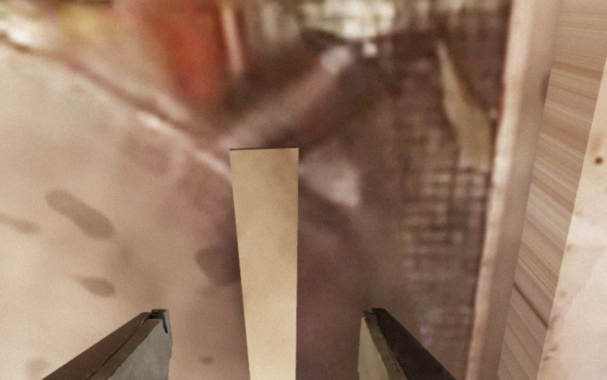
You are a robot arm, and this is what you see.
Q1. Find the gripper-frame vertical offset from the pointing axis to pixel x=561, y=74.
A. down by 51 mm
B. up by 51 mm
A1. B

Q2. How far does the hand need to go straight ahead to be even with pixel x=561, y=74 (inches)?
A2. 0.2 in

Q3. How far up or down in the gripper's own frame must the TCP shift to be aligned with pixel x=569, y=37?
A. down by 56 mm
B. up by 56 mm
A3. B

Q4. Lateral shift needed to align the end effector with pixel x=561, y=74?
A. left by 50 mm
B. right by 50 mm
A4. B

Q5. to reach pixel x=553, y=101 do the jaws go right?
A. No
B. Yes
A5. B

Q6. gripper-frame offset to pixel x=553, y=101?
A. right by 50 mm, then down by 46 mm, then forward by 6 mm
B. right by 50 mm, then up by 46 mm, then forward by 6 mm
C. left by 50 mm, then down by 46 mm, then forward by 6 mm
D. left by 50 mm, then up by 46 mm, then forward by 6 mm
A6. B

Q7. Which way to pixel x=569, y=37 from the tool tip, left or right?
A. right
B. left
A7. A

